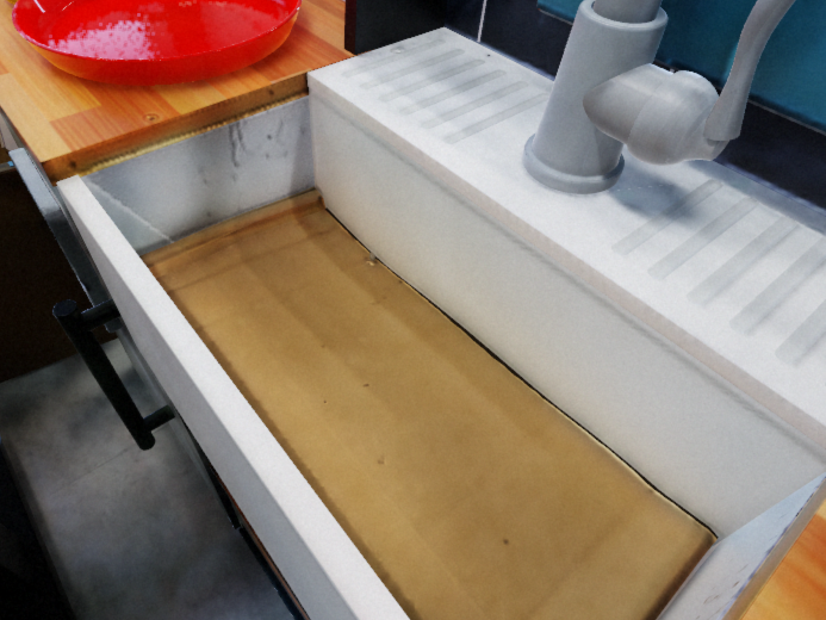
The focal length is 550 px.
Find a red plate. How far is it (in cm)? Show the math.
Location: (162, 14)
Edge pixels: (15, 27), (298, 8)
Size in pixels = sqrt((298 - 15)**2 + (27 - 8)**2) = 284 px
Physical size ~ 18.0 cm
Depth = focal length * physical size / size in pixels = 550 * 18.0 / 284 = 34.9 cm
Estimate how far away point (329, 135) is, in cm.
35.7
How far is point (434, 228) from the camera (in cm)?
31.4
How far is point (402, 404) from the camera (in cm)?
29.3
